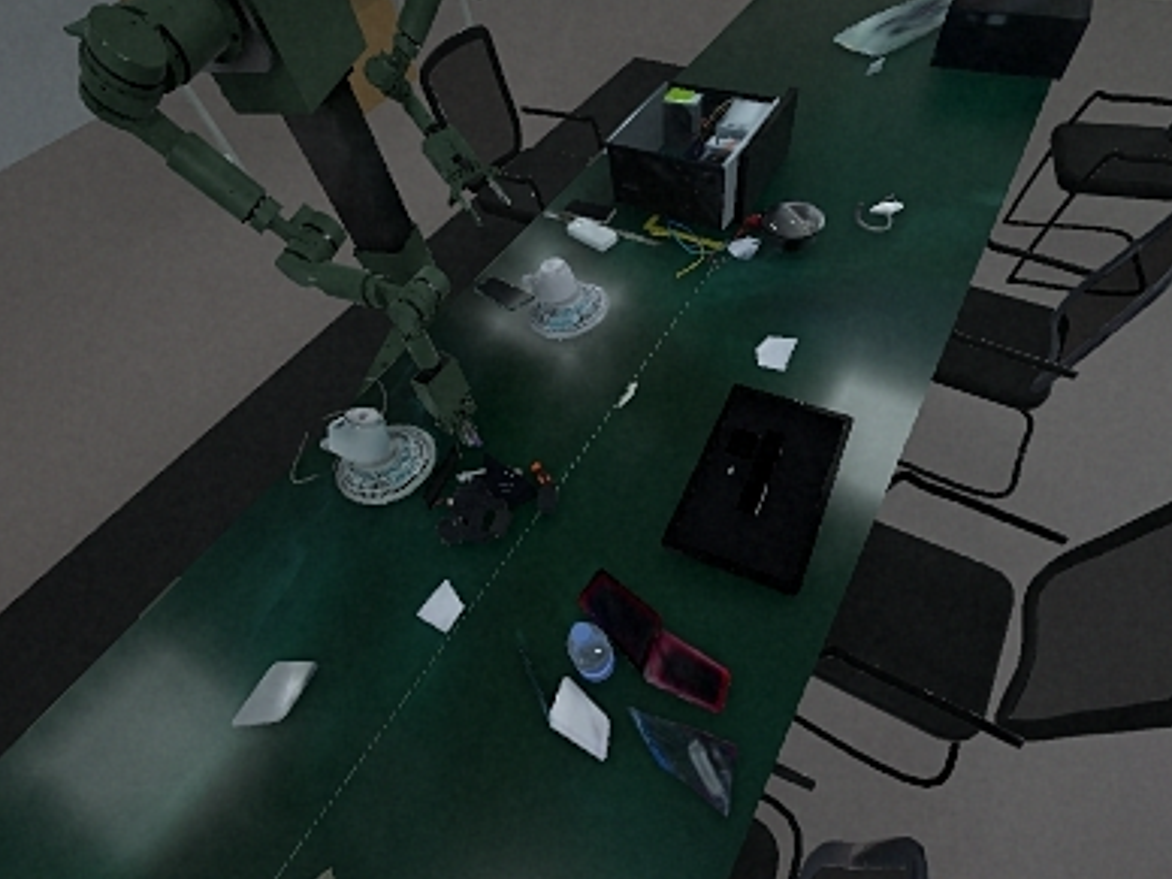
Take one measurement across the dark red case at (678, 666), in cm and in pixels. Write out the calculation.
Real span ≈ 15.5 cm
Opposite edges: (649, 652), (727, 691)
Apparent span = √((727 - 649)² + (691 - 652)²) = 87 px
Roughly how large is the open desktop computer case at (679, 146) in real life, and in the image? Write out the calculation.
Real span ≈ 54.1 cm
Opposite edges: (610, 136), (782, 163)
Apparent span = √((782 - 610)² + (163 - 136)²) = 174 px
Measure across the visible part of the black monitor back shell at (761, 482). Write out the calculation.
Real span ≈ 24.6 cm
Opposite edges: (707, 464), (818, 501)
Apparent span = √((818 - 707)² + (501 - 464)²) = 117 px
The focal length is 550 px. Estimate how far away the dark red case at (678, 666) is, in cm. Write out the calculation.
Depth = focal length × real span / apparent span = 550 × 15.5 / 87 = 98.0 cm
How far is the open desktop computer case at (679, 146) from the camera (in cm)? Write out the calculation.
Depth = focal length × real span / apparent span = 550 × 54.1 / 174 = 171.0 cm
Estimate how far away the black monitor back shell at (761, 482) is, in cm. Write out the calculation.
Depth = focal length × real span / apparent span = 550 × 24.6 / 117 = 115.6 cm
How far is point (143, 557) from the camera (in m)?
2.103
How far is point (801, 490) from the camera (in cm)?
117.4
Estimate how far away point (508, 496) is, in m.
1.189
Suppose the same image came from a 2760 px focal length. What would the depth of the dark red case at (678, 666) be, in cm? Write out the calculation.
Depth = focal length × real span / apparent span = 2760 × 15.5 / 87 = 491.7 cm
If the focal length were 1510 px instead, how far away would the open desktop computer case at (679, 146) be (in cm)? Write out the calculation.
Depth = focal length × real span / apparent span = 1510 × 54.1 / 174 = 469.5 cm
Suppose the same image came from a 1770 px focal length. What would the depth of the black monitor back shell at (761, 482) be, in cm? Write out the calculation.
Depth = focal length × real span / apparent span = 1770 × 24.6 / 117 = 372.2 cm
